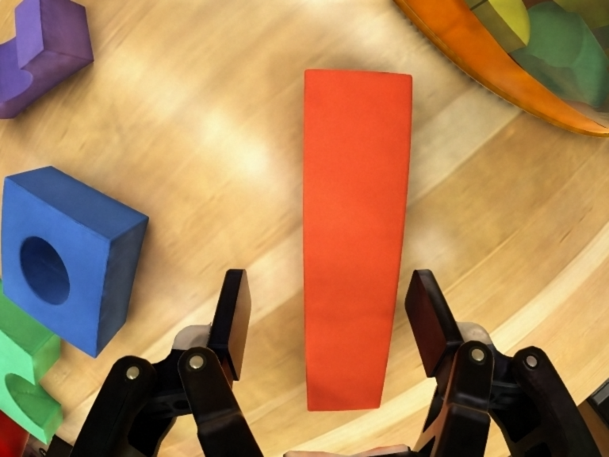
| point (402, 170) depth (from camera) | 10 centimeters |
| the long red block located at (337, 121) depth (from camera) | 10 centimeters |
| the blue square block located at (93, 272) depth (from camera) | 12 centimeters |
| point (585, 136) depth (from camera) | 13 centimeters |
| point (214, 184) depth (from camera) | 14 centimeters |
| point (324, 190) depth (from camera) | 11 centimeters |
